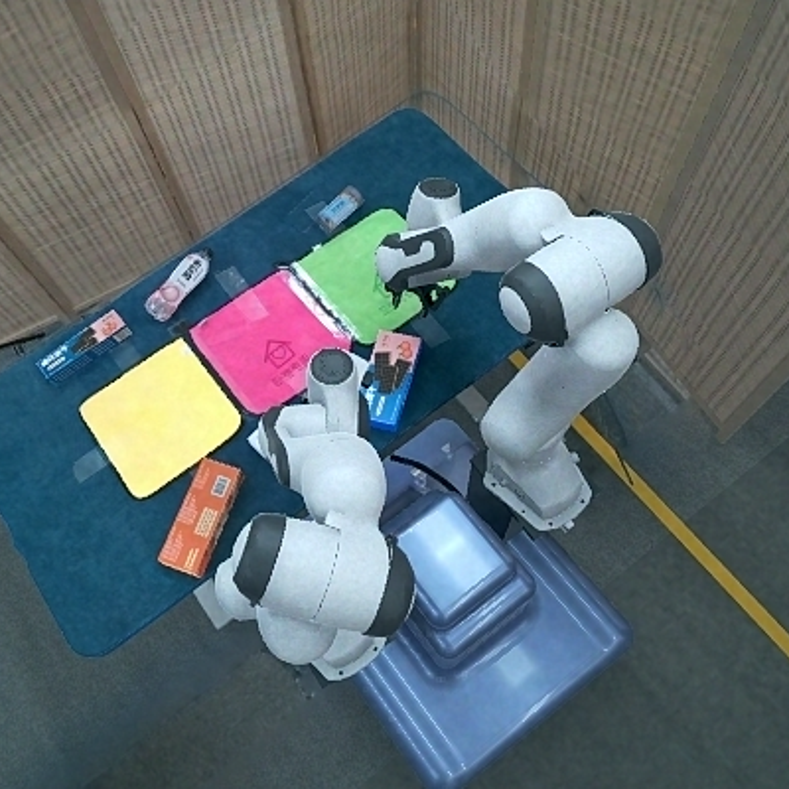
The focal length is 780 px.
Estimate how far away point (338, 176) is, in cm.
197.0
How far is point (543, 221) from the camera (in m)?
1.017
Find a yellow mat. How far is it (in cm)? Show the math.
Pixel: (166, 415)
Edge pixels: (104, 449), (207, 371)
Span in the image = √((207 - 104)² + (449 - 371)²) = 129 px
Physical span ≈ 28.9 cm
Depth = focal length × physical span / span in the image = 780 × 28.9 / 129 = 174.7 cm
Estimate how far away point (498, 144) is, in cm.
255.4
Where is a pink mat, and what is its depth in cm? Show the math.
Pixel: (257, 336)
Edge pixels: (211, 374), (309, 292)
Span in the image = √((309 - 211)² + (374 - 292)²) = 128 px
Physical span ≈ 30.1 cm
Depth = focal length × physical span / span in the image = 780 × 30.1 / 128 = 183.4 cm
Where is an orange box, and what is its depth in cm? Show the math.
Pixel: (219, 482)
Edge pixels: (179, 569), (224, 463)
Span in the image = √((224 - 179)² + (569 - 463)²) = 115 px
Physical span ≈ 23.5 cm
Depth = focal length × physical span / span in the image = 780 × 23.5 / 115 = 159.4 cm
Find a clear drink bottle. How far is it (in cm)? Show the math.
Pixel: (162, 298)
Edge pixels: (152, 315), (206, 254)
Span in the image = √((206 - 152)² + (315 - 254)²) = 81 px
Physical span ≈ 19.9 cm
Depth = focal length × physical span / span in the image = 780 × 19.9 / 81 = 191.6 cm
